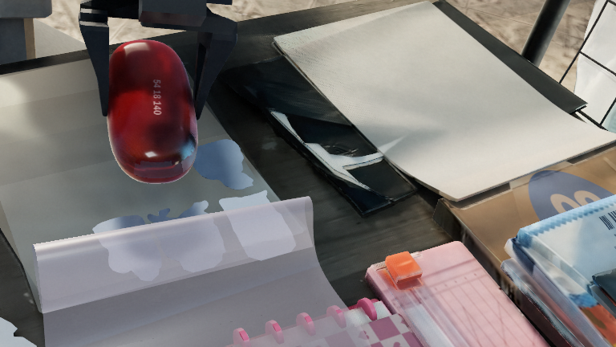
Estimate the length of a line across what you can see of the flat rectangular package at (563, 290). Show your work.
Real span ≈ 2.2 cm
Endpoints: (553, 301), (574, 280)
Span in pixels = √((574 − 553)² + (301 − 280)²) = 30 px
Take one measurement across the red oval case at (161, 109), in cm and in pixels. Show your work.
Real span ≈ 6.7 cm
Endpoints: (107, 115), (193, 107)
Span in pixels = √((193 − 107)² + (115 − 107)²) = 86 px
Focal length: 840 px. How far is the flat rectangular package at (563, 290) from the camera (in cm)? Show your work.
Distance = focal length × real span / span in pixels = 840 × 2.2 / 30 = 61.6 cm
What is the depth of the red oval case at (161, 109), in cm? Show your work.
Distance = focal length × real span / span in pixels = 840 × 6.7 / 86 = 65.4 cm
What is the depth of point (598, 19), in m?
0.933
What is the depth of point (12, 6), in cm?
91.9
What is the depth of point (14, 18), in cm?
95.0
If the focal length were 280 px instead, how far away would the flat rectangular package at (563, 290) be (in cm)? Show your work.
Distance = focal length × real span / span in pixels = 280 × 2.2 / 30 = 20.5 cm
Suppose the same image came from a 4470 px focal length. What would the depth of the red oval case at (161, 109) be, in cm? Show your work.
Distance = focal length × real span / span in pixels = 4470 × 6.7 / 86 = 348.2 cm
